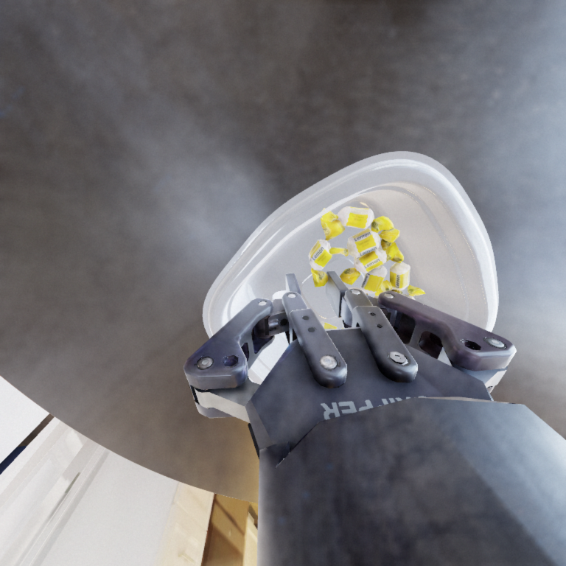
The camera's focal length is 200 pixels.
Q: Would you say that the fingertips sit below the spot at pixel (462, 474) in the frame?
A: No.
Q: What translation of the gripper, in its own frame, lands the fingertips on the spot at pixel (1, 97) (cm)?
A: 18.7 centimetres left; 12.0 centimetres up; 1.0 centimetres forward.
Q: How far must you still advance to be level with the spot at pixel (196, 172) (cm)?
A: 0.8 centimetres.
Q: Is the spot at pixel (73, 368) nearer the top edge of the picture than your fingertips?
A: No.
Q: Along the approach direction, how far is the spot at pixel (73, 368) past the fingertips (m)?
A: 0.012 metres.
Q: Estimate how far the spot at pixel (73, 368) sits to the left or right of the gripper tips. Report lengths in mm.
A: 238 millimetres left.
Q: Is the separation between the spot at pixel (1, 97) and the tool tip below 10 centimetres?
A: No.
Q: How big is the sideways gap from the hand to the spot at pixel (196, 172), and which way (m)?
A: 0.082 metres left.
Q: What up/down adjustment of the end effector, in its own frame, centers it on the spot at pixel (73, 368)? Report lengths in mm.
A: 96 millimetres down.
